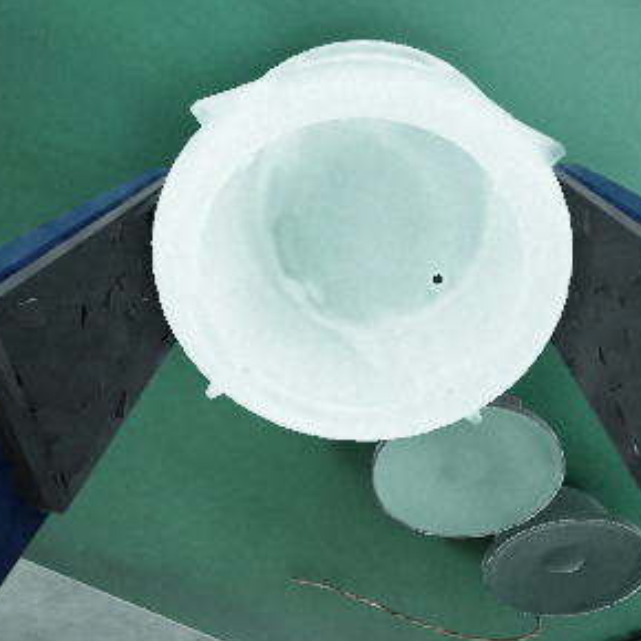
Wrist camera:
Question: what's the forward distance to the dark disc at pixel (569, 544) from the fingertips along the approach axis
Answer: about 10mm

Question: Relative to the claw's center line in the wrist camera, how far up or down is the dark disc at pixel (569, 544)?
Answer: 104mm down

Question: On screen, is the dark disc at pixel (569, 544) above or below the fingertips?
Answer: below

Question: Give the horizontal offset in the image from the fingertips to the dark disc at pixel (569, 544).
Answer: 65mm to the right

